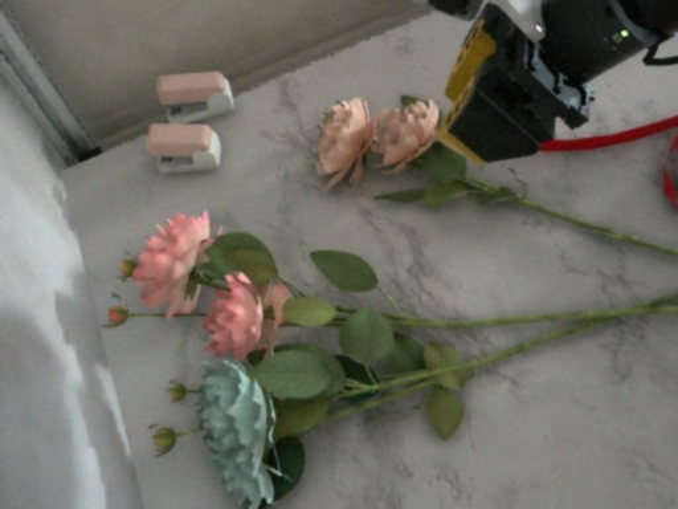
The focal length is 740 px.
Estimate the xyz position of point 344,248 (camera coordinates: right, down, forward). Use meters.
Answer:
(0.005, -0.005, 0.606)

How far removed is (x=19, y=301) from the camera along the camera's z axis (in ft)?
1.49

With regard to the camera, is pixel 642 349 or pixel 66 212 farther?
pixel 66 212

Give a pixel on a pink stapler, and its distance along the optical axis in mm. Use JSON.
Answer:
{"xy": [205, 92], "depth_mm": 691}

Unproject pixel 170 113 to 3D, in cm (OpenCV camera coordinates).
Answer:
(-16.3, -13.6, 71.5)

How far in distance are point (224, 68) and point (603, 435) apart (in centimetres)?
51.8

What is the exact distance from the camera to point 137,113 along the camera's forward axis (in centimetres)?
77.6

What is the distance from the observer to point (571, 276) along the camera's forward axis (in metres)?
0.56

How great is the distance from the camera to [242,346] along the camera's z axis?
1.631 feet

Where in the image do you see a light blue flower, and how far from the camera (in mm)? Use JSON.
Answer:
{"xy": [261, 430], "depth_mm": 470}

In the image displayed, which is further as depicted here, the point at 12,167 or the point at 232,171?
the point at 232,171

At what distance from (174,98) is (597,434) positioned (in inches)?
18.27

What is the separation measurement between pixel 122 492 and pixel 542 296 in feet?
1.07

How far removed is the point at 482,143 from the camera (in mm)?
468

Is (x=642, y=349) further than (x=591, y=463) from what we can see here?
Yes

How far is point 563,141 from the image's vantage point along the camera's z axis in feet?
2.00

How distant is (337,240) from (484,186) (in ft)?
0.42

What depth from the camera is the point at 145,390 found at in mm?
566

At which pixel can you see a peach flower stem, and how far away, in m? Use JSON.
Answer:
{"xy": [335, 142], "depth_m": 0.608}

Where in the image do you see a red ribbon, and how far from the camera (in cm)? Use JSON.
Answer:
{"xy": [644, 130], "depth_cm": 60.7}

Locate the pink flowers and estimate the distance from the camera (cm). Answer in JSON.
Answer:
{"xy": [241, 301], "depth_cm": 49.8}

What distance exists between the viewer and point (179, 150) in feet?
2.16
